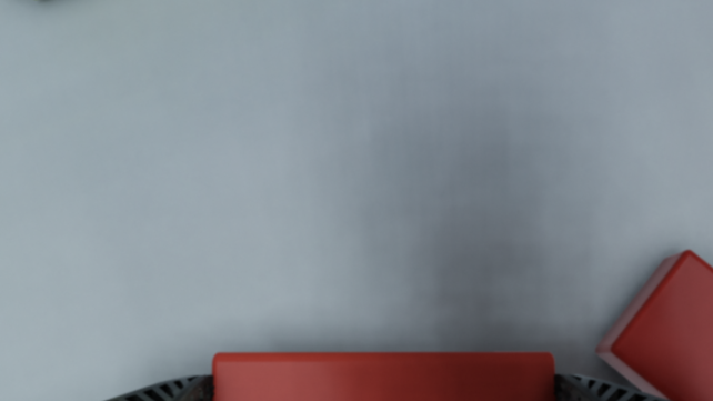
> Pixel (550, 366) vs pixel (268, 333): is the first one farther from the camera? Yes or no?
no
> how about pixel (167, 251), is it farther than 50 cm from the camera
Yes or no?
no
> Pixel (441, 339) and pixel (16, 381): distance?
10.1 cm
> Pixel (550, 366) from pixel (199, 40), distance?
12.2 cm
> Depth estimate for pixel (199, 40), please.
21.4 cm
